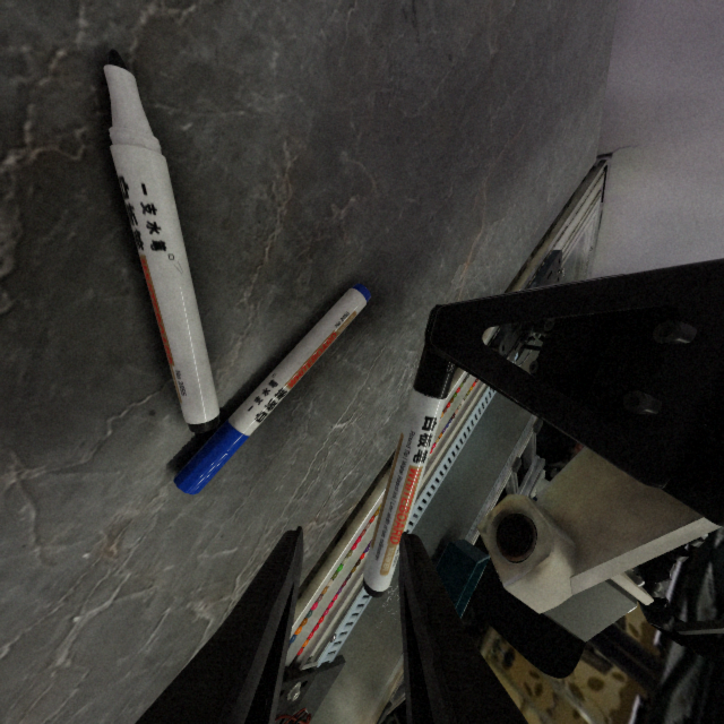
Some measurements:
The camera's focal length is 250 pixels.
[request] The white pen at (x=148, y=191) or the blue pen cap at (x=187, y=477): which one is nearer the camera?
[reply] white pen
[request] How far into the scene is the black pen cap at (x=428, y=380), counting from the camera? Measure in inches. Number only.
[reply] 3.8
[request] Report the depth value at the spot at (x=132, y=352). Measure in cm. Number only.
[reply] 9.9
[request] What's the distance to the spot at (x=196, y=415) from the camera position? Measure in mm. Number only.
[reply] 109
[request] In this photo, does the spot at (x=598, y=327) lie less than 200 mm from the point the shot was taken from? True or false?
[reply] True.
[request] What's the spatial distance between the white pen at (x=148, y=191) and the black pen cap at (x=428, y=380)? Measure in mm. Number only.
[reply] 111
